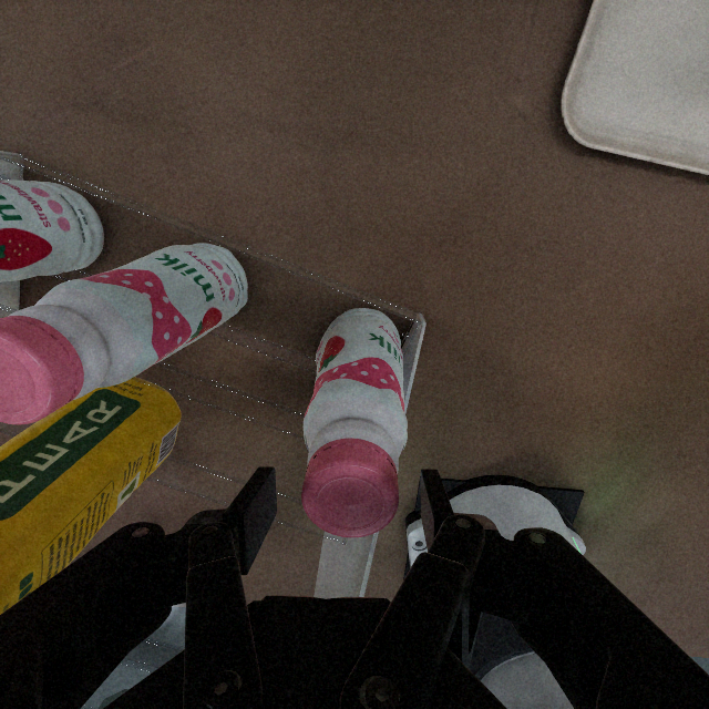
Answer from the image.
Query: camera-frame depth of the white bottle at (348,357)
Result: It's about 0.218m away.
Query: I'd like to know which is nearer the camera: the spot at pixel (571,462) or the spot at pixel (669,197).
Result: The closer one is the spot at pixel (669,197).
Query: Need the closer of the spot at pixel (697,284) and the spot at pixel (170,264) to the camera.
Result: It looks like the spot at pixel (170,264) is nearer.
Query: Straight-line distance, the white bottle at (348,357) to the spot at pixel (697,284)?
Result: Somewhere around 0.306m.
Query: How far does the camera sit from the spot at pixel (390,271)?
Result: 0.311m.
